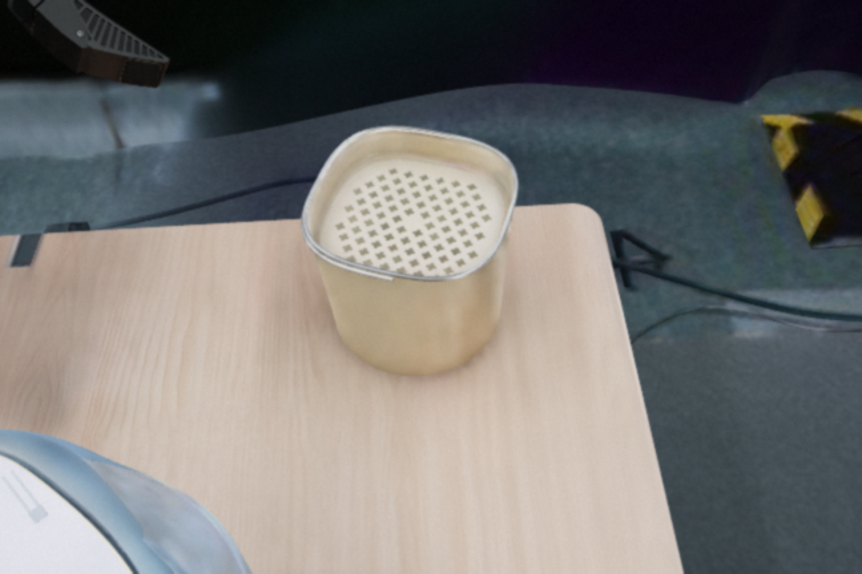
The perforated beige container at 334,186 — how wide is it in reality?
Answer: 14.5 centimeters
